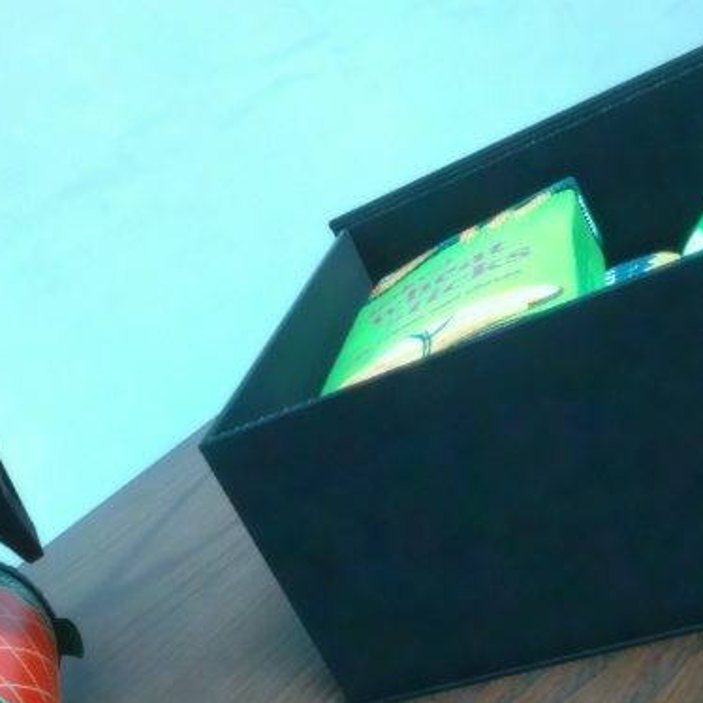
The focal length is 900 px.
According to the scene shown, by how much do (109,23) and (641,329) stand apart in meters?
0.441

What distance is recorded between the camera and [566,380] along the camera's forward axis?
16.9 cm

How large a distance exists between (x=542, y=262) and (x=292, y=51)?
0.417 metres

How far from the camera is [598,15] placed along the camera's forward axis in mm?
813

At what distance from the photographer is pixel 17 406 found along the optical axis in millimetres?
468

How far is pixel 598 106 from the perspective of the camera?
321mm

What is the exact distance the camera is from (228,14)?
1.885 ft

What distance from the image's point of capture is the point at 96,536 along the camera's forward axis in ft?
1.347

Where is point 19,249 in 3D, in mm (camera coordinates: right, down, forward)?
(-174, -51, 478)

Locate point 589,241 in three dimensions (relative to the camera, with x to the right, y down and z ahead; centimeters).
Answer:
(7.1, -3.1, 28.0)

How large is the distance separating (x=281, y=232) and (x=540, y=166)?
279 mm

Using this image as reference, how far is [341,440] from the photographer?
0.181 meters

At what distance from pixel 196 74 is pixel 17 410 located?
0.744 feet

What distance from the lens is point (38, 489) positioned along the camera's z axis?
47.0 cm

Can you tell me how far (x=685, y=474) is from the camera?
172 mm

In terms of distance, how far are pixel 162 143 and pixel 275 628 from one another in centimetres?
35.1

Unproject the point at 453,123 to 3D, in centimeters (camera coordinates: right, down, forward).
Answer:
(7.4, -16.2, 69.3)
